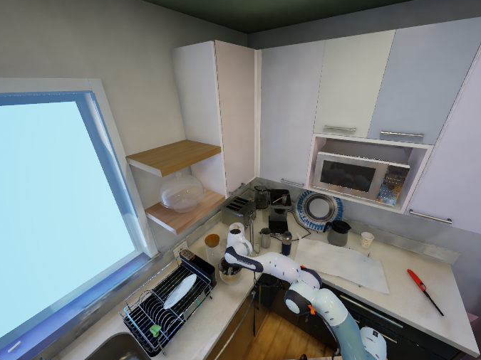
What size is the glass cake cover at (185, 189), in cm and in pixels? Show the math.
True span ~ 24.6 cm
Edge pixels: (159, 189), (203, 189)
Span in pixels = 203 - 159 = 44 px
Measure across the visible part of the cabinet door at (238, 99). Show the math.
True span ~ 91.3 cm
Edge pixels: (233, 44), (246, 184)
Span in pixels = sqrt((246 - 233)**2 + (184 - 44)**2) = 141 px
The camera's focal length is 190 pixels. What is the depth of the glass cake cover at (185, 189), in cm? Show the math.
Distance from the camera = focal length * true span / span in pixels = 190 * 24.6 / 44 = 106.2 cm
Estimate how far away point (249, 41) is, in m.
1.574
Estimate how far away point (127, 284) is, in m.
1.172
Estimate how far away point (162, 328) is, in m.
1.009
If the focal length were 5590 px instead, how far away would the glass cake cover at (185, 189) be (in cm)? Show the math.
Distance from the camera = focal length * true span / span in pixels = 5590 * 24.6 / 44 = 3125.3 cm
